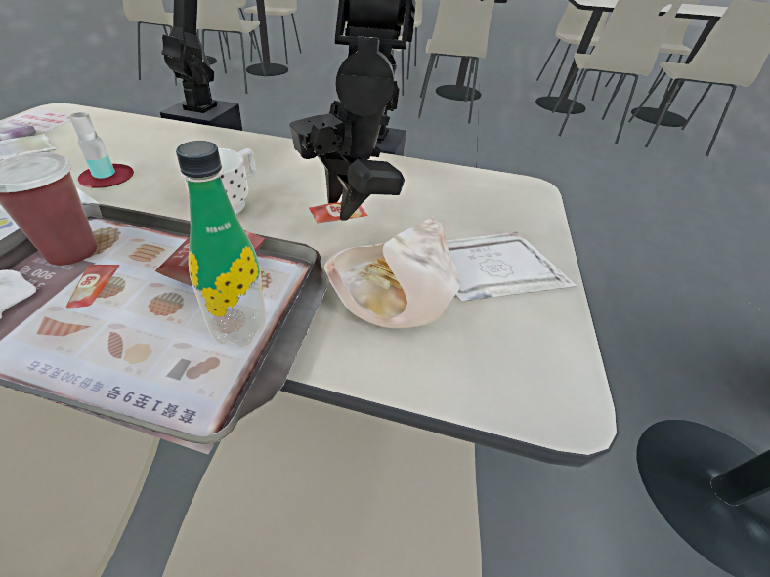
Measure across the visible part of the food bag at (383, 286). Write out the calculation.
Physical size ≈ 14.2 cm
Opposite edges: (343, 302), (452, 261)
Size in pixels = √((452 − 343)² + (302 − 261)²) = 116 px
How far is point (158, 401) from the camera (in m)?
0.361
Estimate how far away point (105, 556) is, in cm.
53.4
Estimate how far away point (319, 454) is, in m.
0.637
